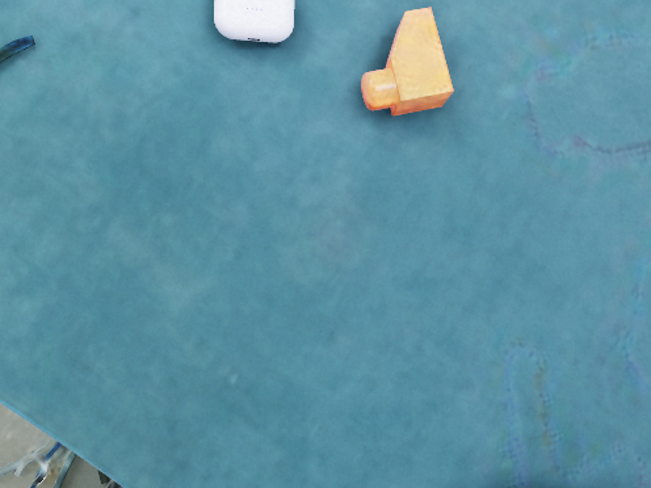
Prompt: Checking: how far is the spot at pixel (x=436, y=458) from my camera right now?
Response: 17.6 inches

Prompt: How far away does the white earbud case located at (x=263, y=21) sit from the point where this was shot?
Response: 18.0 inches

Prompt: Could you check if the orange angular block located at (x=407, y=70) is closer to the camera than 10 inches? (Y/N)
Response: N

